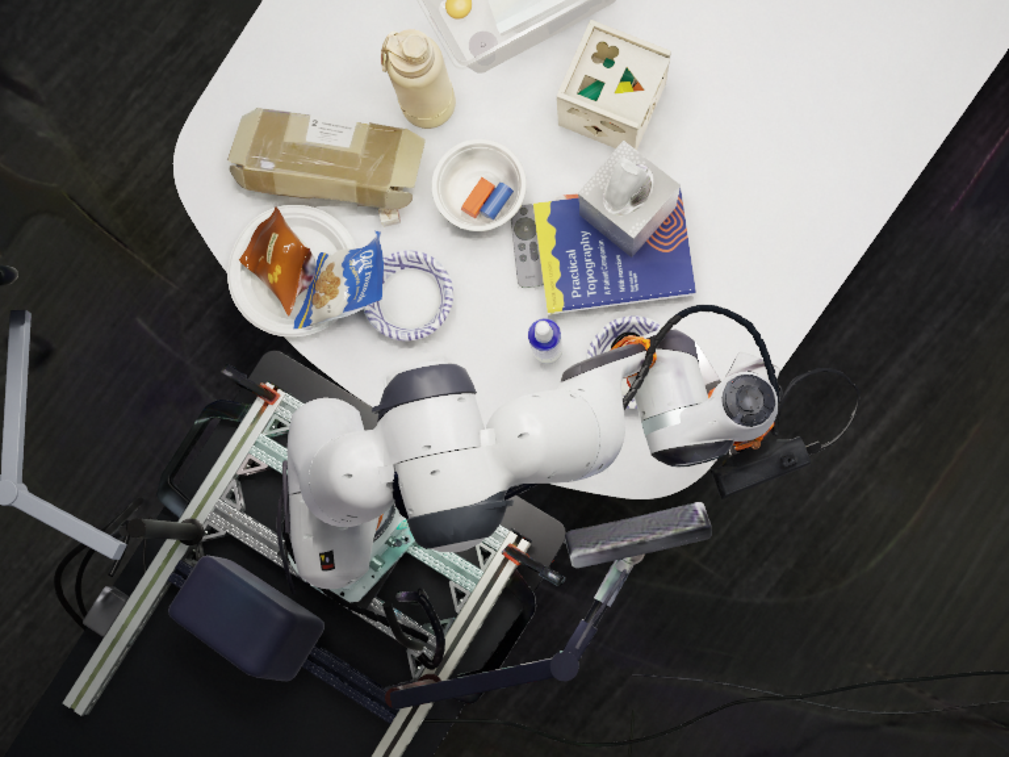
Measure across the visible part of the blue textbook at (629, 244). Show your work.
True span ≈ 24.3 cm
Opposite edges: (540, 256), (688, 237)
Span in the image = √((688 - 540)² + (256 - 237)²) = 149 px
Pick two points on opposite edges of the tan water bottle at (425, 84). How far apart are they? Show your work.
True span ≈ 8.9 cm
Opposite edges: (396, 95), (449, 76)
Span in the image = √((449 - 396)² + (95 - 76)²) = 56 px
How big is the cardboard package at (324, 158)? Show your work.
True span ≈ 31.6 cm
Opposite edges: (232, 145), (417, 172)
Span in the image = √((417 - 232)² + (172 - 145)²) = 187 px
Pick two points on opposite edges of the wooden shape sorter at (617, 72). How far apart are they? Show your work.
True span ≈ 19.1 cm
Opposite edges: (591, 139), (632, 35)
Span in the image = √((632 - 591)² + (139 - 35)²) = 112 px
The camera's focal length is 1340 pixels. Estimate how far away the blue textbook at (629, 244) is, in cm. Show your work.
Distance = focal length · true span / span in the image = 1340 · 24.3 / 149 = 218.5 cm
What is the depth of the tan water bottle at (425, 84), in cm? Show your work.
Distance = focal length · true span / span in the image = 1340 · 8.9 / 56 = 213.0 cm
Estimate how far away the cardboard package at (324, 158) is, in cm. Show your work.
Distance = focal length · true span / span in the image = 1340 · 31.6 / 187 = 226.4 cm
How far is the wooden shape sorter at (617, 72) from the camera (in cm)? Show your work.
Distance = focal length · true span / span in the image = 1340 · 19.1 / 112 = 228.5 cm
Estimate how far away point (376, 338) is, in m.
2.237
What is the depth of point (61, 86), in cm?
316.6
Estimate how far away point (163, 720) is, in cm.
215.7
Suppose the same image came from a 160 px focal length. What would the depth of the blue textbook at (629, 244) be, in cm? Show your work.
Distance = focal length · true span / span in the image = 160 · 24.3 / 149 = 26.1 cm
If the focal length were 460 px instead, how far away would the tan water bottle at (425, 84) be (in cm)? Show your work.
Distance = focal length · true span / span in the image = 460 · 8.9 / 56 = 73.1 cm
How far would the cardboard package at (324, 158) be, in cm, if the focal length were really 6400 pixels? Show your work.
Distance = focal length · true span / span in the image = 6400 · 31.6 / 187 = 1081.5 cm
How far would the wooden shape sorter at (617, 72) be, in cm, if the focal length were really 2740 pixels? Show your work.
Distance = focal length · true span / span in the image = 2740 · 19.1 / 112 = 467.3 cm
